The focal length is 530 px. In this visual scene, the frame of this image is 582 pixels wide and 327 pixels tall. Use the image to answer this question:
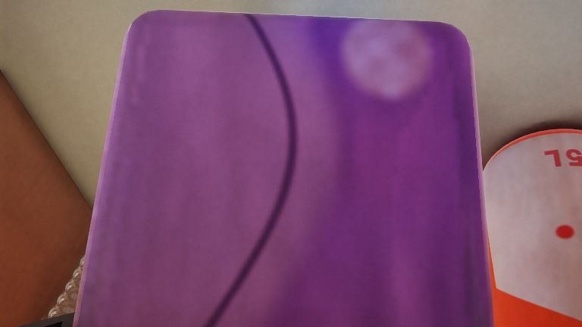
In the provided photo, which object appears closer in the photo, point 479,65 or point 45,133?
point 479,65

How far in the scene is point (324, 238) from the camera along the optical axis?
88 millimetres

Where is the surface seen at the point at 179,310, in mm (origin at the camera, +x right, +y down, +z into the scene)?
(-18, 24, 85)

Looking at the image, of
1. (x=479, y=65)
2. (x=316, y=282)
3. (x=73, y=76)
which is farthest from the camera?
(x=73, y=76)

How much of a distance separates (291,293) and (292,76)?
0.130 ft

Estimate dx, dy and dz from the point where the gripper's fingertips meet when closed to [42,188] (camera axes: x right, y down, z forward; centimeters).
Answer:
(-19.4, -1.7, 29.4)

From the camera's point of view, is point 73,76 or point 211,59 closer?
point 211,59

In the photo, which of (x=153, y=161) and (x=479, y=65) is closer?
(x=153, y=161)

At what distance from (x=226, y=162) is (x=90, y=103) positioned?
1.056ft

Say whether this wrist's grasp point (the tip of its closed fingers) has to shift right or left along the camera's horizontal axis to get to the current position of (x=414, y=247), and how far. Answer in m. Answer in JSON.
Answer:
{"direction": "right", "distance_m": 0.022}

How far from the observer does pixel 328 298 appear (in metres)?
0.085

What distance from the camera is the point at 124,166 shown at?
0.093 meters

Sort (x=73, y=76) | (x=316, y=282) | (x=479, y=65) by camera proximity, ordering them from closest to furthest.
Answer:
(x=316, y=282)
(x=479, y=65)
(x=73, y=76)

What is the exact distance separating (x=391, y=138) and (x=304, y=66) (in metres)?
0.021

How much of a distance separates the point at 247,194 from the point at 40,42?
31.8cm

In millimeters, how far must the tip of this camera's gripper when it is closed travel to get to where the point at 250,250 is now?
41

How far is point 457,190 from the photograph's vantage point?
9.2 centimetres

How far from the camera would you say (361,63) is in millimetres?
100

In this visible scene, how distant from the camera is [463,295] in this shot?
0.086 meters

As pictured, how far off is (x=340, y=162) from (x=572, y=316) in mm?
182

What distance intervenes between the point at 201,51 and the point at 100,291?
4.7cm

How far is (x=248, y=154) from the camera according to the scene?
0.093 meters

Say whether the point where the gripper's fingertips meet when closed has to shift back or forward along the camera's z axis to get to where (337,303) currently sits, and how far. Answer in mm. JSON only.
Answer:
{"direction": "back", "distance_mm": 36}

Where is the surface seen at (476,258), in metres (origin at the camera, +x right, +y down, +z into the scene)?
(0.031, 0.016, 0.089)

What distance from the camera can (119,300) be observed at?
8.5cm

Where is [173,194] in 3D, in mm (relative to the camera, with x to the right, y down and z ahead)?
(-20, 5, 91)

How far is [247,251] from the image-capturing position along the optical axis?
0.087 meters
